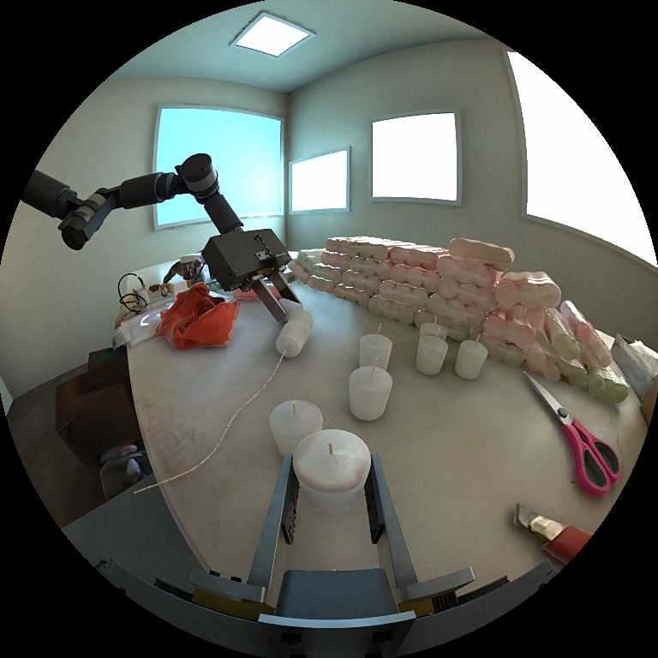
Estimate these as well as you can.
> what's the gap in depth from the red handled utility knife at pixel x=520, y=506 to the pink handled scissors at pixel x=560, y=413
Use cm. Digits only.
6.4
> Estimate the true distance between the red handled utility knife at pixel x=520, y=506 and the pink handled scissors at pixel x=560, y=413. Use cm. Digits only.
14.4
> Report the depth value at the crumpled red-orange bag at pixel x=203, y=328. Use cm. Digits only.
30.3
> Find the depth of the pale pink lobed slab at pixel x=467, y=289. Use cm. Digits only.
30.4
